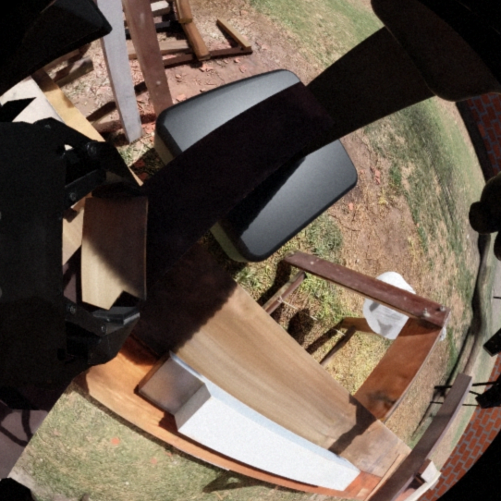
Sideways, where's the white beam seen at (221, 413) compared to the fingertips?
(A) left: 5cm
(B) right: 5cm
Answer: B
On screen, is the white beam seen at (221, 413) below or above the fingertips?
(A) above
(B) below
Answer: B
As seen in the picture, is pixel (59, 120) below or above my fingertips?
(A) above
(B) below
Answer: A
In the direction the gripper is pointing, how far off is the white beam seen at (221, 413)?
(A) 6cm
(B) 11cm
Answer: A
